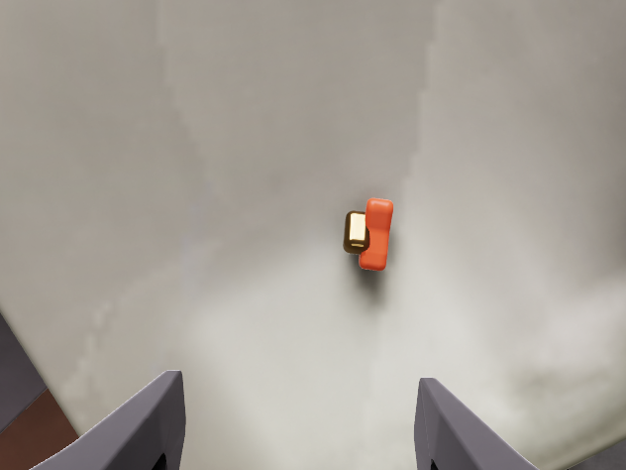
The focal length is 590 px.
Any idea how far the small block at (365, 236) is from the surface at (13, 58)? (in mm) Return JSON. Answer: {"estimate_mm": 131}
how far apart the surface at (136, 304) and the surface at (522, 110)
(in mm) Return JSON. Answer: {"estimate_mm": 145}
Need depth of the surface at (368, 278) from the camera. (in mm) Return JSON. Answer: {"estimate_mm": 203}
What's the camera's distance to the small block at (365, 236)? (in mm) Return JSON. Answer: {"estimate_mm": 189}
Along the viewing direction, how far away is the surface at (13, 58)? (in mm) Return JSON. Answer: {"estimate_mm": 192}
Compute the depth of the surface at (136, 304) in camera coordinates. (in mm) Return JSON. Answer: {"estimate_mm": 206}
